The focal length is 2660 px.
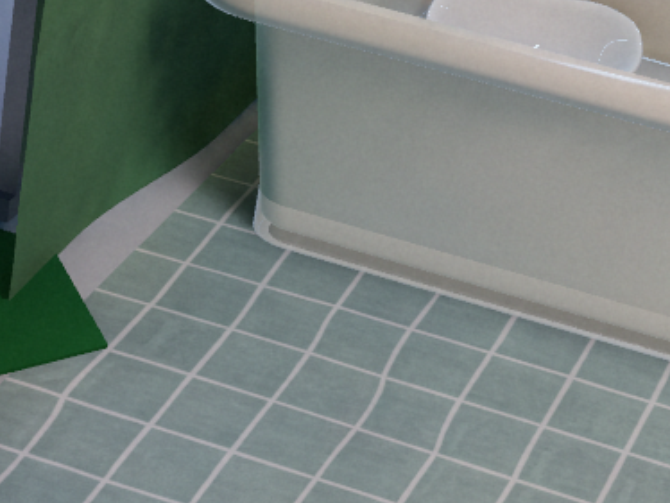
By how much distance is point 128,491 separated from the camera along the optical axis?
1.140m

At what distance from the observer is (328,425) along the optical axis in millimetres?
1209

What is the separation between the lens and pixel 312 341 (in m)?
1.272

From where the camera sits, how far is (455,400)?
49.00 inches

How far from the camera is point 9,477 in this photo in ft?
3.726

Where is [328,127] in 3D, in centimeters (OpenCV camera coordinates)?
(-0.3, -6.1, 130.1)

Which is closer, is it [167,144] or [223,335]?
[223,335]

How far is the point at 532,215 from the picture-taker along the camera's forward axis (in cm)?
129.0

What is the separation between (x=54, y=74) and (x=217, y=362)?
15.4cm

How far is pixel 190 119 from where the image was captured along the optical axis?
1.432m

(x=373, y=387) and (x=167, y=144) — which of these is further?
(x=167, y=144)

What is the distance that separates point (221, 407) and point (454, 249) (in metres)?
0.169

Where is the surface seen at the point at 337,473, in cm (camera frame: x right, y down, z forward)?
(0.1, 9.8, 117.6)

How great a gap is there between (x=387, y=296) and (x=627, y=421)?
144 mm

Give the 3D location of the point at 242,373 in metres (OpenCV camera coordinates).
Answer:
(-0.043, 0.057, 1.237)

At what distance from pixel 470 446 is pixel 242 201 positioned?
23.5 cm

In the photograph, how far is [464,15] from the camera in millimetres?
1569

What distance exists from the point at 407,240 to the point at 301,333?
0.082 m

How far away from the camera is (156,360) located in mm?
1235

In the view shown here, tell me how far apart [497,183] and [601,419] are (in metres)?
0.127
